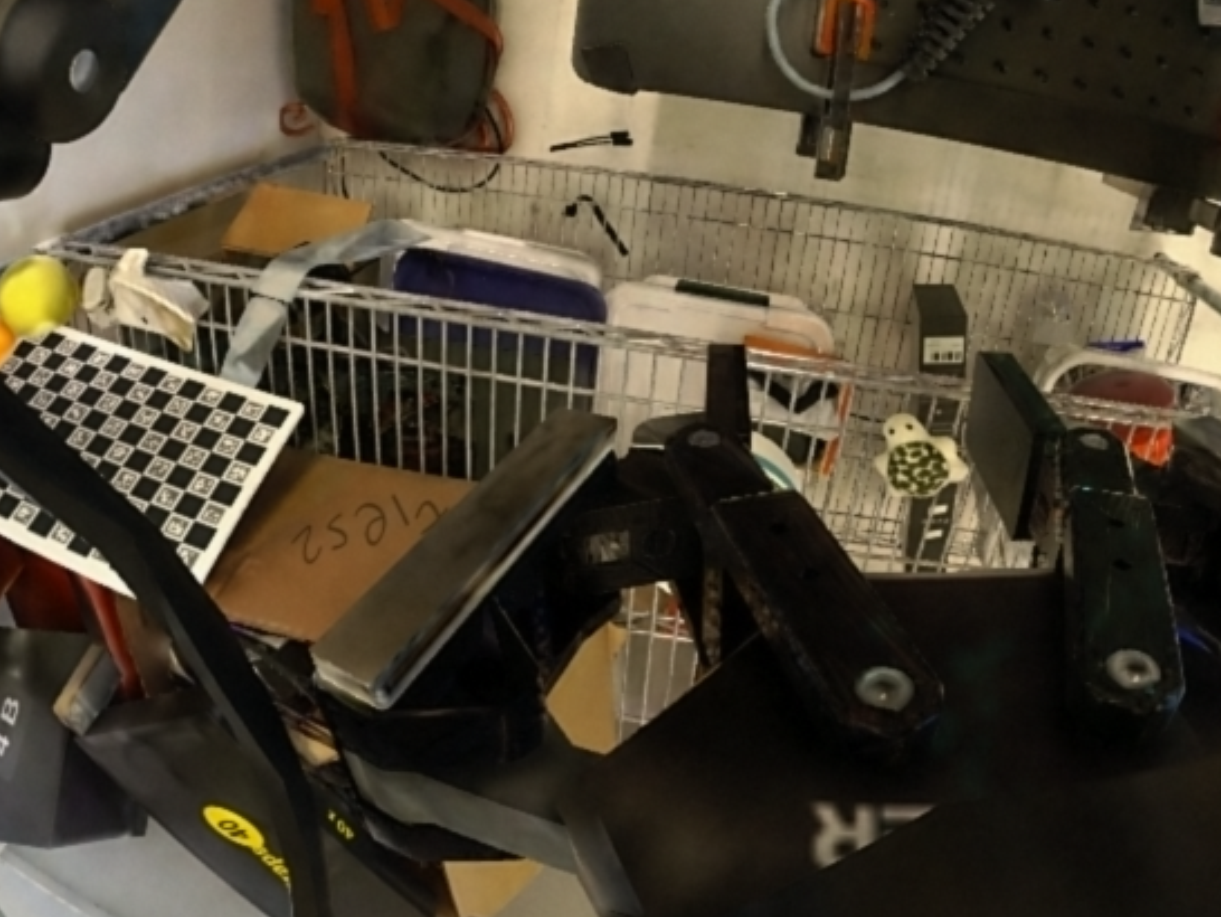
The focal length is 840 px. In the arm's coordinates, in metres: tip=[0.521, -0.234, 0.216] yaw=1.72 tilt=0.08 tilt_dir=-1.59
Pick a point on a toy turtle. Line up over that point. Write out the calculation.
Toy turtle: at (906, 452)
Where the gripper would land: (818, 160)
Gap right in the picture: about 0.076 m
Gap up in the picture: about -0.208 m
Picture right, in the arm's axes = (cos(yaw), sin(yaw)) = (cos(1.72), sin(1.72)) = (-0.149, 0.989)
Picture up, in the arm's axes = (-sin(yaw), cos(yaw)) = (-0.989, -0.149)
Move = gap right * picture right + gap up * picture up = 0.076 * (-0.149, 0.989) + (-0.208) * (-0.989, -0.149) = (0.194, 0.106) m
New position = tip + move = (0.521, -0.234) + (0.194, 0.106) = (0.715, -0.128) m
Length of the move = sqrt(0.194^2 + 0.106^2) = 0.221 m
Lined up to begin with (within 0.02 m)? 0.221 >= 0.02, so no
